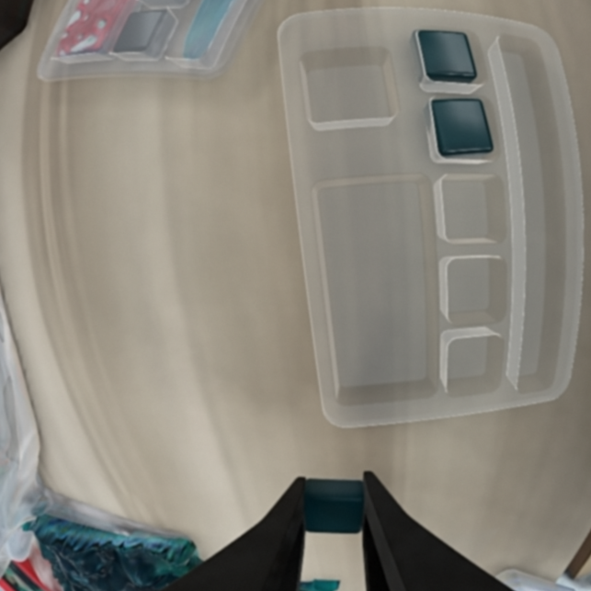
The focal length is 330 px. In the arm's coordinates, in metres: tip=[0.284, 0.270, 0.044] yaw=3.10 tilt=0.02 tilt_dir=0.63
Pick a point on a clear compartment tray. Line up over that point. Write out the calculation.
Clear compartment tray: pixel (504, 238)
Where the gripper would land: (336, 432)
Gap right in the picture: about 0.056 m
Gap up in the picture: about 0.082 m
Picture right, in the arm's axes = (cos(yaw), sin(yaw)) = (cos(3.10), sin(3.10)) = (-0.999, 0.042)
Picture up, in the arm's axes = (-sin(yaw), cos(yaw)) = (-0.042, -0.999)
Move = gap right * picture right + gap up * picture up = 0.056 * (-0.999, 0.042) + 0.082 * (-0.042, -0.999) = (-0.059, -0.080) m
Goal = tip + move = (0.284, 0.270) + (-0.059, -0.080) = (0.225, 0.190) m
Distance to move = sqrt((-0.059)^2 + (-0.080)^2) = 0.099 m
Already lined up (within 0.02 m)? 0.099 >= 0.02, so no
